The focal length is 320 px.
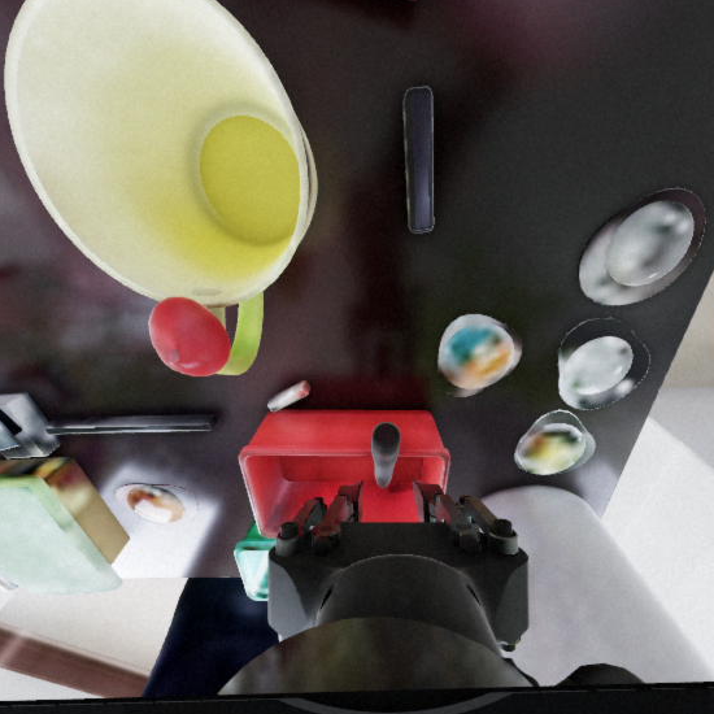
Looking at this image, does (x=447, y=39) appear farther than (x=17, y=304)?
No

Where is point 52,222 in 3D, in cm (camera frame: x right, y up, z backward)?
(-18.9, 8.1, -21.8)

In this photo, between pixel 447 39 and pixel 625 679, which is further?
pixel 447 39

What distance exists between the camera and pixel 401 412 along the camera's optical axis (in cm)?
26.0

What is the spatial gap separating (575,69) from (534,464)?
0.269 meters

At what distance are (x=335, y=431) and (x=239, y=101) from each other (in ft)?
0.660

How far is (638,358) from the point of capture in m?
0.233

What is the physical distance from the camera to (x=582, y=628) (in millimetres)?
183

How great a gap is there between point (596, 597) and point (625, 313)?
196 mm

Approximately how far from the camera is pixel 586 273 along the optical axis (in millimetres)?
210

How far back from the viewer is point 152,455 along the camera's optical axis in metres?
0.301

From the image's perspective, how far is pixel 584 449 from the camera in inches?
10.70

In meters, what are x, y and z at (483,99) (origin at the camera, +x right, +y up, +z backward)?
(0.068, 0.134, -0.178)

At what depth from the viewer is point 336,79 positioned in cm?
18.0

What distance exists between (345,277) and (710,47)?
216 millimetres

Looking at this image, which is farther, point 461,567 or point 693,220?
point 693,220

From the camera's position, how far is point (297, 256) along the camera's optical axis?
21.8cm
